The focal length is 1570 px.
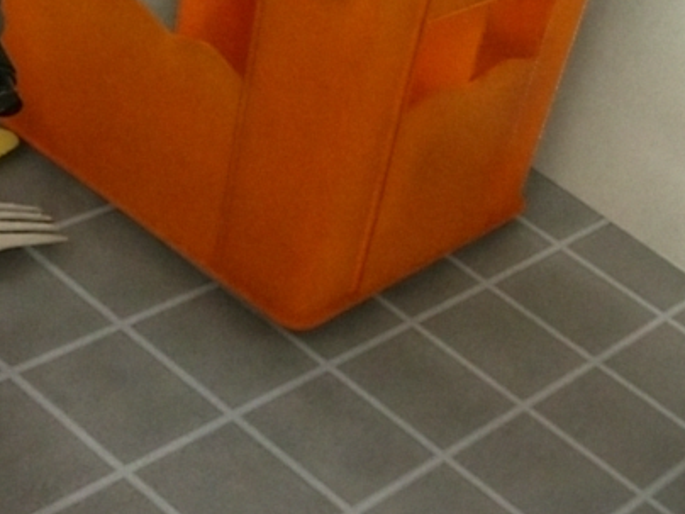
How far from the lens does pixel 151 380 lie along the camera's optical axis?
0.458 meters

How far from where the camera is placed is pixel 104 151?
512 mm

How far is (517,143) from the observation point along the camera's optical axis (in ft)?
1.757

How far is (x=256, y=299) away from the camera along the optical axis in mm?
488

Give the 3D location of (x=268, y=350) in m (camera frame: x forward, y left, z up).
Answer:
(0.479, 0.022, -0.028)

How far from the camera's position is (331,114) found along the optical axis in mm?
441

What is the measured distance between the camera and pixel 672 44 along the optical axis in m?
0.535

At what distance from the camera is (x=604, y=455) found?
0.470 m

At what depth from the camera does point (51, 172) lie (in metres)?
0.531

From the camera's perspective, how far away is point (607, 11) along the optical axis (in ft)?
1.805

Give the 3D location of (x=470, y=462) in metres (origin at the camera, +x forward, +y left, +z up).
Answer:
(0.456, -0.037, -0.060)

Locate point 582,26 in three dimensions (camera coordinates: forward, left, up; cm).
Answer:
(56.0, -8.6, 8.3)
